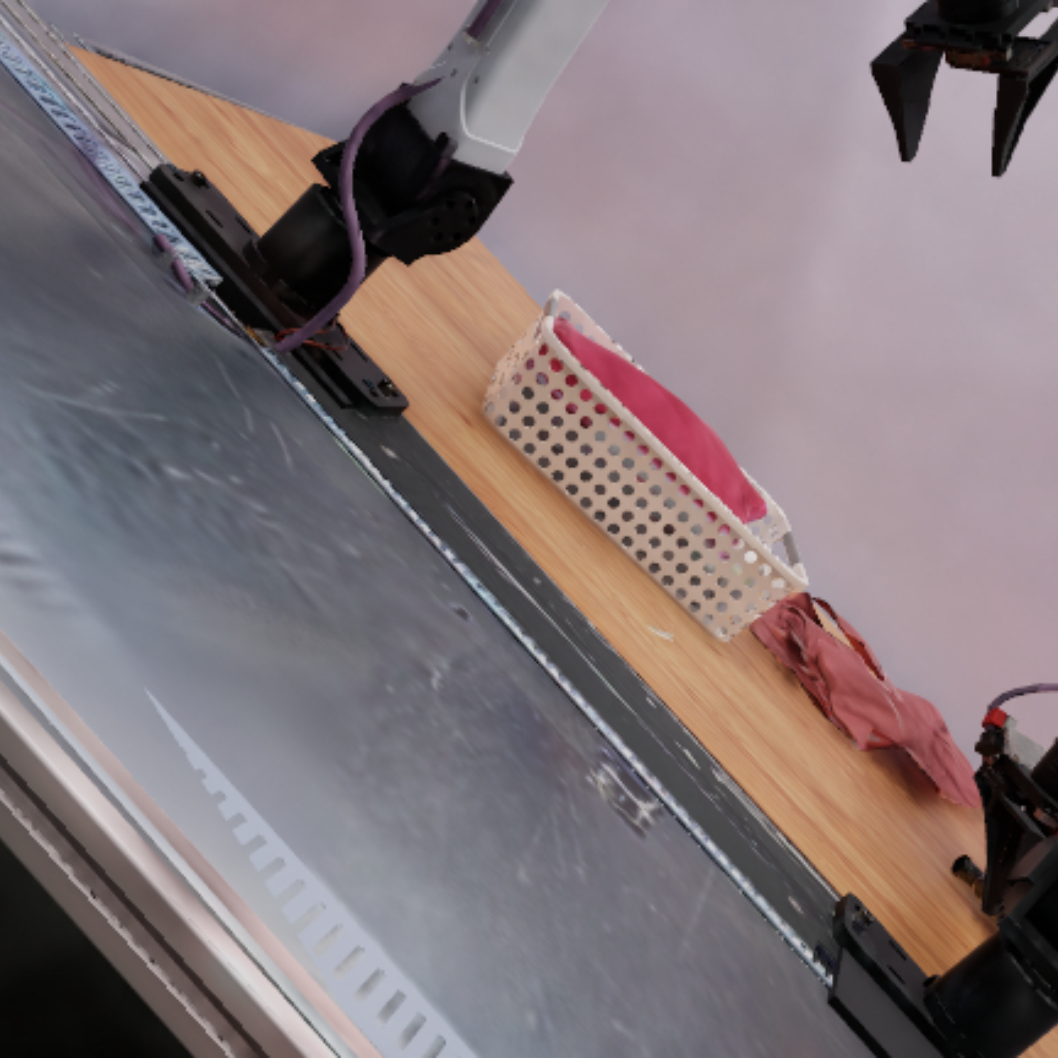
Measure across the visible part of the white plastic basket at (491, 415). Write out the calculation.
Physical size ~ 29.3 cm
Edge pixels: (513, 345), (772, 604)
Size in pixels = sqrt((772 - 513)**2 + (604 - 345)**2) = 366 px
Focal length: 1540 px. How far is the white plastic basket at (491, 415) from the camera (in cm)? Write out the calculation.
Distance = focal length * physical size / size in pixels = 1540 * 29.3 / 366 = 123.3 cm
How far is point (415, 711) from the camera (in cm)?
68.5
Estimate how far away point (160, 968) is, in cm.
46.0
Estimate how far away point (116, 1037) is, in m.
1.526
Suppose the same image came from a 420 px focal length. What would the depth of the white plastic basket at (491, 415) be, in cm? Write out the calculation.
Distance = focal length * physical size / size in pixels = 420 * 29.3 / 366 = 33.6 cm
